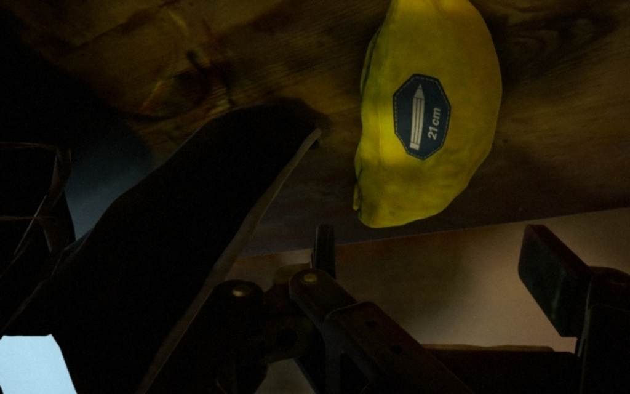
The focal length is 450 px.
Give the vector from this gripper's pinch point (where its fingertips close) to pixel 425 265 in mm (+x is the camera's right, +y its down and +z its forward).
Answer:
(69, 52, 281)

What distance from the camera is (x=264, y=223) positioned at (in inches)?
18.27

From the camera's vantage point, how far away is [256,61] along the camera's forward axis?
11.13 inches

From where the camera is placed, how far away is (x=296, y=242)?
0.493 meters

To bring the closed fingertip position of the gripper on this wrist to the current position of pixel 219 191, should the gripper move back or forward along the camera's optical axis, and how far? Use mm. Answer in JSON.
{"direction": "forward", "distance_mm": 34}

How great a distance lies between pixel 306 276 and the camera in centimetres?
12.3

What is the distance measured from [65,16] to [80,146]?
0.462 ft

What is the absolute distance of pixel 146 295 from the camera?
0.176 meters

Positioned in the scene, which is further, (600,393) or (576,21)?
(576,21)

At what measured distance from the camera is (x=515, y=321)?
388mm

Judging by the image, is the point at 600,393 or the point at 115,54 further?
the point at 115,54

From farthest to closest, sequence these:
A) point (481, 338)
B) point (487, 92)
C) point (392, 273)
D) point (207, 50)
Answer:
point (392, 273)
point (481, 338)
point (207, 50)
point (487, 92)

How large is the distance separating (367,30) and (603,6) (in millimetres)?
118

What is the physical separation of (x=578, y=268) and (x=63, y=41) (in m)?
0.307

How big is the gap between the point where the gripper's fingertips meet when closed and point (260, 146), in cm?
10.0

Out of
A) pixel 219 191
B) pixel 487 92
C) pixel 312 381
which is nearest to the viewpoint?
pixel 312 381

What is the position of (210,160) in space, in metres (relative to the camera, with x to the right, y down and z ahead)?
(-0.050, -0.017, 0.215)

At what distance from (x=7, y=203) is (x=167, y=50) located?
0.419 feet

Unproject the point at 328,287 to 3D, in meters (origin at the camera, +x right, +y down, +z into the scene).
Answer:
(0.003, 0.024, 0.118)

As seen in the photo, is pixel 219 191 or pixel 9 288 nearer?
pixel 219 191

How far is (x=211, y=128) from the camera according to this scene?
0.230 meters

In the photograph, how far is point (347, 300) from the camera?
0.112 metres

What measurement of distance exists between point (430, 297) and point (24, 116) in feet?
1.175

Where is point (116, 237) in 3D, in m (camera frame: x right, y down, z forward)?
(-0.083, 0.017, 0.188)

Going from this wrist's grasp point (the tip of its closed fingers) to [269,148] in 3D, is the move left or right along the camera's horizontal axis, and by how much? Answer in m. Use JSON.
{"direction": "left", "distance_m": 0.066}

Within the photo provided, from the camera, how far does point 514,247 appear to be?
0.421 meters

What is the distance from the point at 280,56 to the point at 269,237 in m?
0.252
